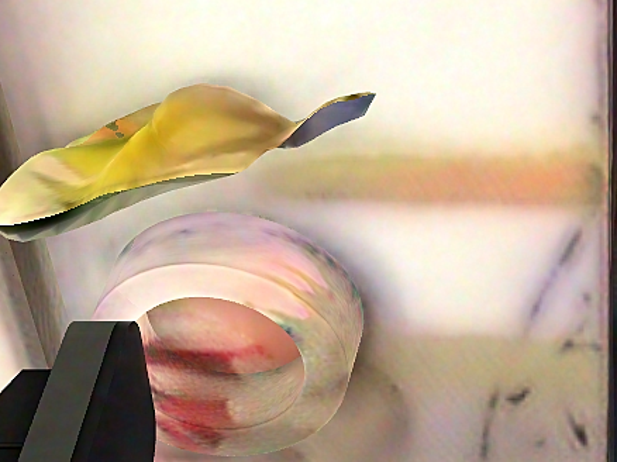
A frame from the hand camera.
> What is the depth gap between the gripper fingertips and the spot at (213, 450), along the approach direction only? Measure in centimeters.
approximately 23.4 cm
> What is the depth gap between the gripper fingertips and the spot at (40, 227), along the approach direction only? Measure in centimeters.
approximately 21.6 cm
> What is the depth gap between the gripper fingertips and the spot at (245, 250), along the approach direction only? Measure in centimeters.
approximately 24.6 cm
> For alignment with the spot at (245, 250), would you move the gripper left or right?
left
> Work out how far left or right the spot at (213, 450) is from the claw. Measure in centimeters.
left by 9.3 cm
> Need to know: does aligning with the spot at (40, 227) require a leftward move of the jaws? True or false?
true
